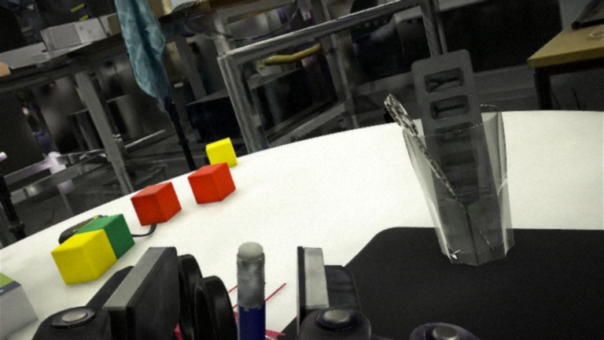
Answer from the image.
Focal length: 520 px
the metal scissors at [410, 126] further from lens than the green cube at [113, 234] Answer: No.
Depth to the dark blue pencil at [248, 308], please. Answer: 5.3 inches.
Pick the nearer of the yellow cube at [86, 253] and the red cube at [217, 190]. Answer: The yellow cube.
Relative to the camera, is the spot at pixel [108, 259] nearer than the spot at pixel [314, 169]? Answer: Yes.
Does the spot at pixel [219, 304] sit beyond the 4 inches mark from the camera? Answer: Yes.
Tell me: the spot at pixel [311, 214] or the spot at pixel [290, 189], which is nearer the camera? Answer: The spot at pixel [311, 214].
